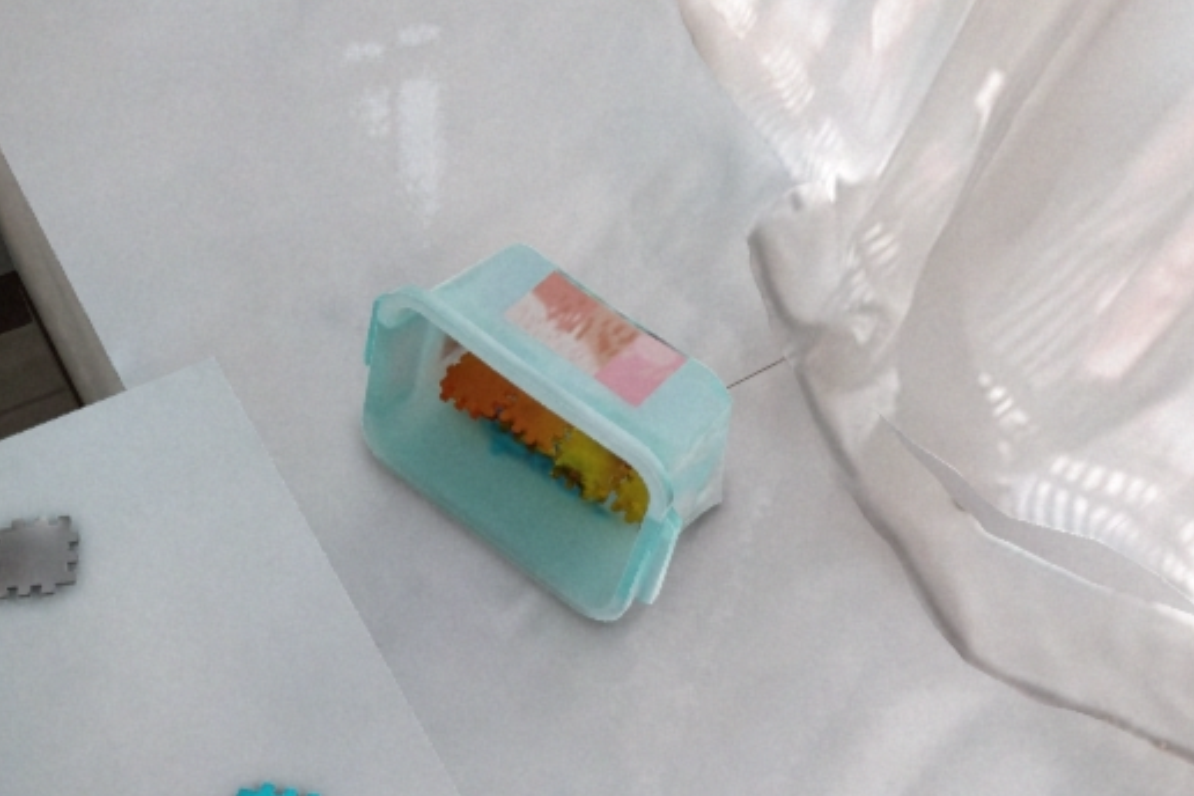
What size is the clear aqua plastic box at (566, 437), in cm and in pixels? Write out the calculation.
Physical span ≈ 27.5 cm
Edge pixels: (372, 304), (691, 522)
Span in pixels = √((691 - 372)² + (522 - 304)²) = 386 px
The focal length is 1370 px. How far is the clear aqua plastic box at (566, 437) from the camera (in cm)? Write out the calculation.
Depth = focal length · physical span / span in pixels = 1370 · 27.5 / 386 = 97.6 cm
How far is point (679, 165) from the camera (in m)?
1.240
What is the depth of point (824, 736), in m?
0.963
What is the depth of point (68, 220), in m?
1.093
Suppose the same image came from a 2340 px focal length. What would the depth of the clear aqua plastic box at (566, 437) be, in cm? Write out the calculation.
Depth = focal length · physical span / span in pixels = 2340 · 27.5 / 386 = 166.7 cm
